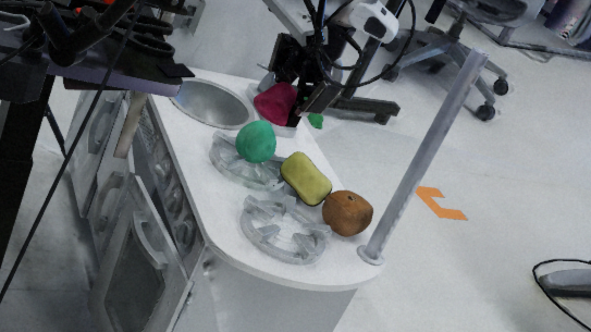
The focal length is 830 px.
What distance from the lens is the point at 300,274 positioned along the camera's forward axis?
1.15 meters

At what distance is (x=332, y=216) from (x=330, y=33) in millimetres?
286

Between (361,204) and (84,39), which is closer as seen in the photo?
(84,39)

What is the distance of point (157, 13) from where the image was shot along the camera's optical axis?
4.827 ft

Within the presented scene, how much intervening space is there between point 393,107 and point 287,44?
5.529ft

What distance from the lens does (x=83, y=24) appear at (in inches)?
30.17

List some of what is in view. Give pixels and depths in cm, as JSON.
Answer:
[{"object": "cabinet door", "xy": [107, 211], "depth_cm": 146.0}, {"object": "brown rounded block", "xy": [358, 213], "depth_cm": 124.9}, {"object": "toy oven door", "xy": [147, 311], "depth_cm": 128.6}, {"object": "magenta beet toy", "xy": [279, 106], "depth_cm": 119.5}]

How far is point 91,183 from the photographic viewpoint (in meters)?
1.65

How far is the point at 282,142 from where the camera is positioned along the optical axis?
1458 millimetres

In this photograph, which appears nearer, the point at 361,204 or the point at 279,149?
the point at 361,204

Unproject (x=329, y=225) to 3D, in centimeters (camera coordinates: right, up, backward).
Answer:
(5.0, -8.9, -123.7)

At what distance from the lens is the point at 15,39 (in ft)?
2.68

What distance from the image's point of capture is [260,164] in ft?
4.30

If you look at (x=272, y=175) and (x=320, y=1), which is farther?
(x=272, y=175)

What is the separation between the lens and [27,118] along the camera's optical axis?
1.15 metres

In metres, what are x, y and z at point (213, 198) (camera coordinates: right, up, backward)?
(-0.120, -0.048, -1.222)

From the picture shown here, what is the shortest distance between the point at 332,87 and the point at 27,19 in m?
0.44

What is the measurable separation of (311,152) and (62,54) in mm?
731
